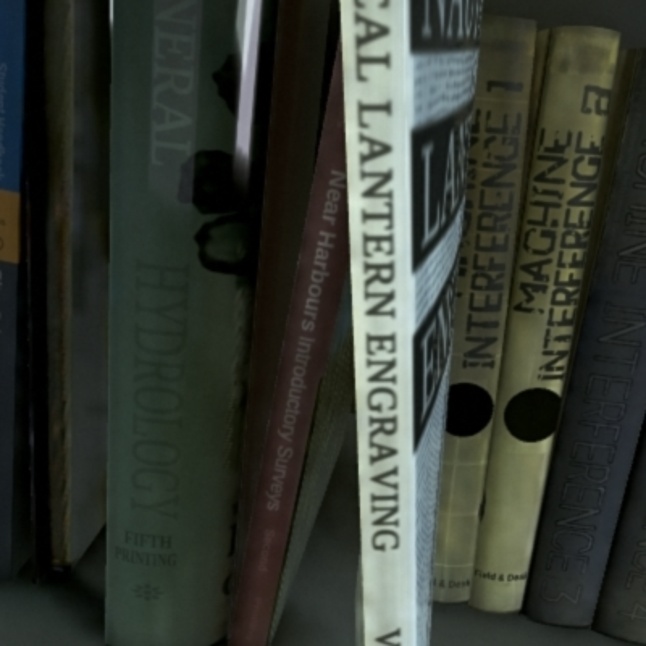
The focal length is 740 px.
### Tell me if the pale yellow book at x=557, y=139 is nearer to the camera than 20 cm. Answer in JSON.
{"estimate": false}

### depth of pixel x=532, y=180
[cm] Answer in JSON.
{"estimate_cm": 27.6}

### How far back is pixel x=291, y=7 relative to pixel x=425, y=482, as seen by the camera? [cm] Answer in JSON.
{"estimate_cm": 15.4}

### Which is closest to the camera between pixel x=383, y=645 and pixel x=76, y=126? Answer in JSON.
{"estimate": "pixel x=383, y=645"}

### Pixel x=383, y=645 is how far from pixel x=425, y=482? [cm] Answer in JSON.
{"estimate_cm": 2.0}

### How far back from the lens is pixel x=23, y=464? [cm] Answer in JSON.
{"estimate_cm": 30.1}

